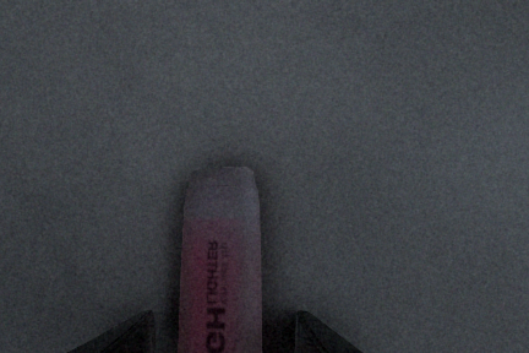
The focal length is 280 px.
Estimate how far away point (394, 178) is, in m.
0.09
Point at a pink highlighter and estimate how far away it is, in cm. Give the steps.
Pixel: (224, 280)
Opposite edges: (181, 259), (260, 259)
Size in pixels = 260 - 181 = 79 px
Actual size ~ 2.4 cm
Depth = focal length * actual size / size in pixels = 280 * 2.4 / 79 = 8.5 cm
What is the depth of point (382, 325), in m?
0.08
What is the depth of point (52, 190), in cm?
11.0
